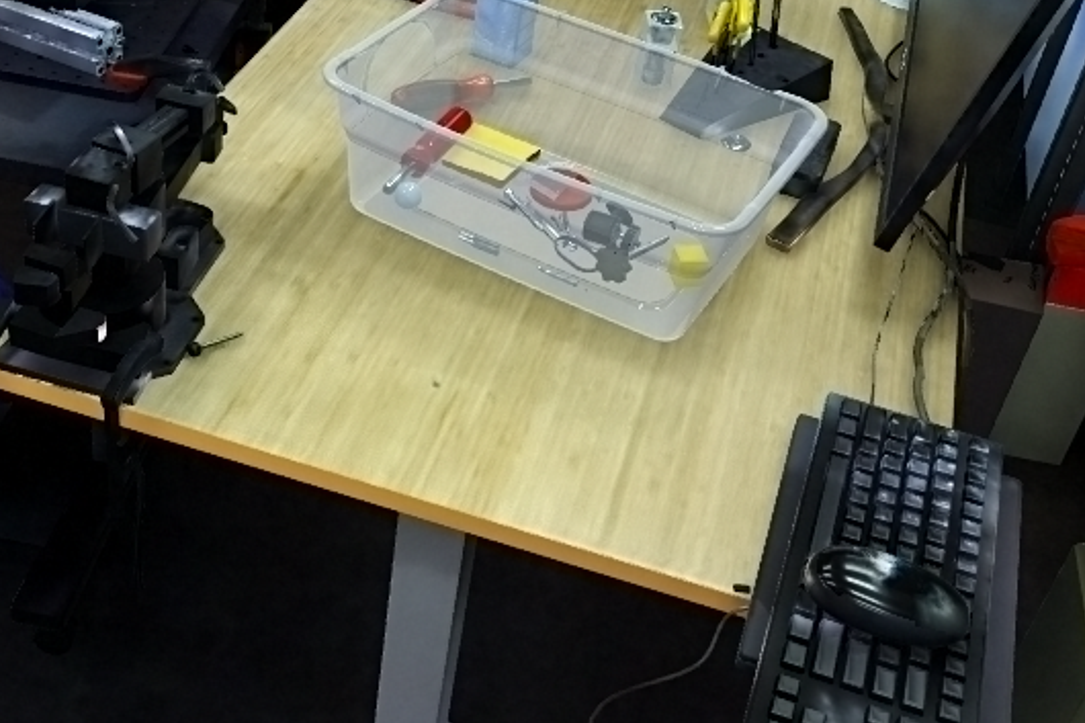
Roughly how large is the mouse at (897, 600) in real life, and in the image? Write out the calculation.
Physical size ≈ 10.7 cm
Endpoints: (804, 569), (969, 624)
Size in pixels = √((969 − 804)² + (624 − 569)²) = 174 px
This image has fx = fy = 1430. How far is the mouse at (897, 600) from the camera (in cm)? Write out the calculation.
Depth = focal length × physical size / size in pixels = 1430 × 10.7 / 174 = 87.9 cm
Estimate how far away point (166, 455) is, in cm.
216.0
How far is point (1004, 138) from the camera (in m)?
3.216
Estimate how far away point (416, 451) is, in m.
1.086
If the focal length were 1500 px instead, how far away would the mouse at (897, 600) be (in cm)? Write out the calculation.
Depth = focal length × physical size / size in pixels = 1500 × 10.7 / 174 = 92.2 cm
